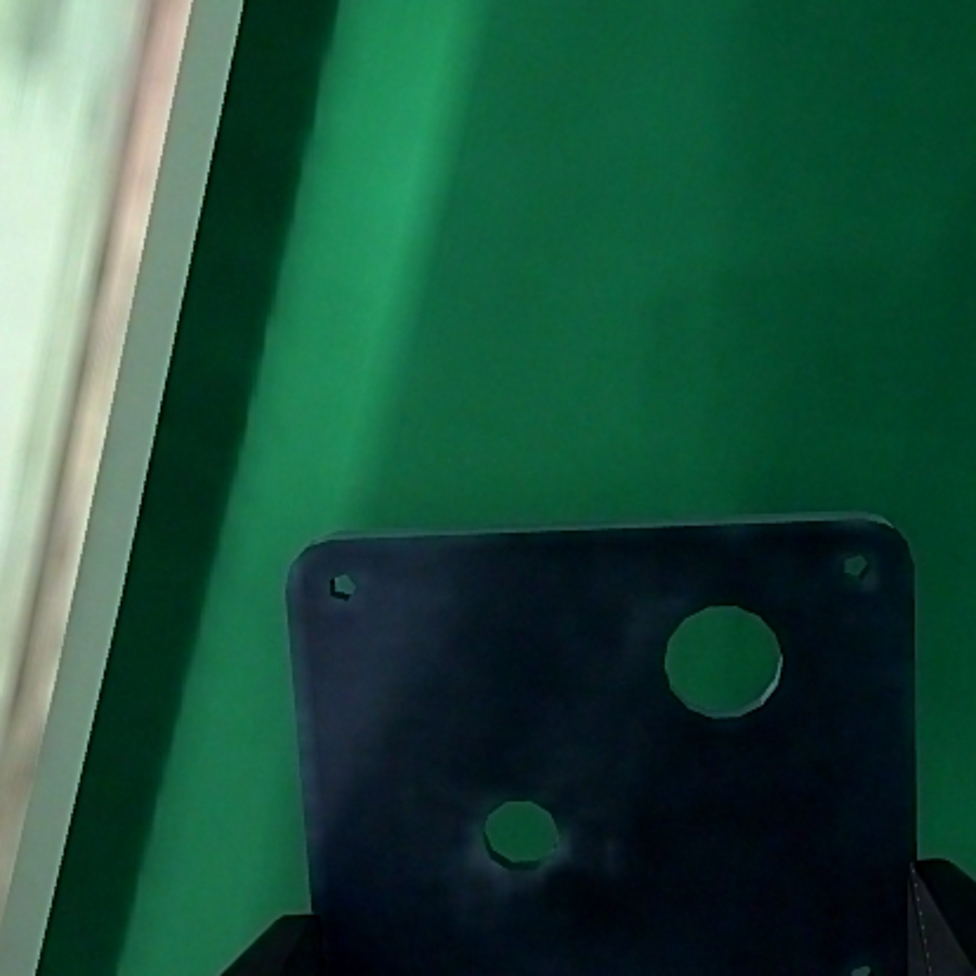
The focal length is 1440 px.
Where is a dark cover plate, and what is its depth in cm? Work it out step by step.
Location: (510, 696)
Endpoints: (299, 768), (916, 760)
Size in pixels = √((916 − 299)² + (768 − 760)²) = 617 px
Actual size ≈ 4.5 cm
Distance = focal length × actual size / size in pixels = 1440 × 4.5 / 617 = 10.5 cm
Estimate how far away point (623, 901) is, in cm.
10.7
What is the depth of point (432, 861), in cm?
10.7
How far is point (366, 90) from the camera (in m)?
0.141
